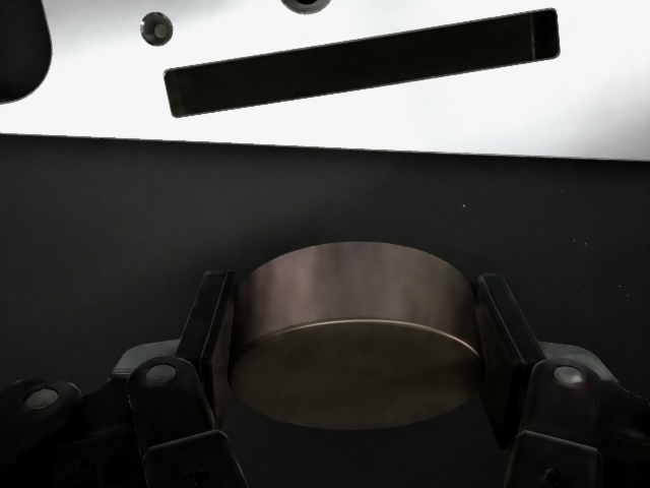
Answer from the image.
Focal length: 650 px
nearest pick (pixel (80, 480), pixel (612, 192)): pixel (80, 480)
farther item, pixel (518, 477) vs pixel (410, 147): pixel (410, 147)
pixel (10, 270) z distance from camera: 19.2 cm
farther of pixel (554, 134) and pixel (600, 430): pixel (554, 134)
